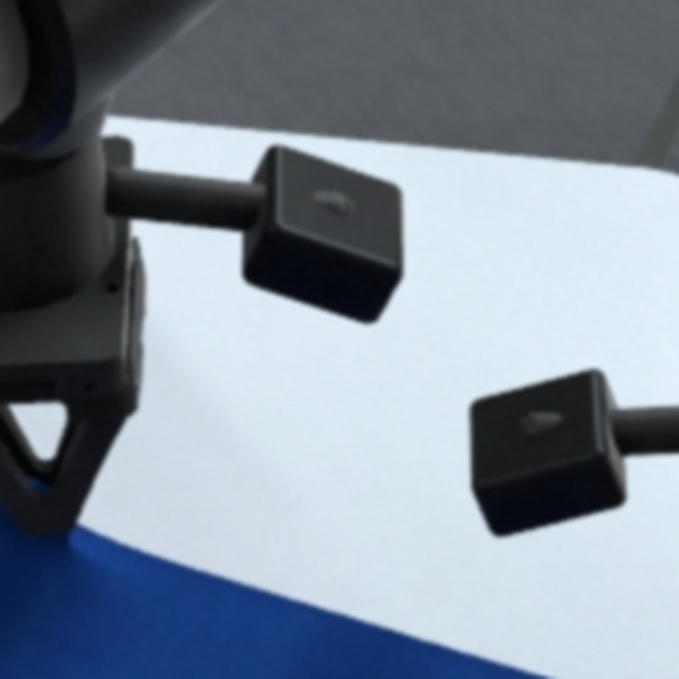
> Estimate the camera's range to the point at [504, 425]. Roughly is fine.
1.4 m
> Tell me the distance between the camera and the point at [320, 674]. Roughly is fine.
1.5 m
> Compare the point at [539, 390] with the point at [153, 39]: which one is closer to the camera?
the point at [153, 39]
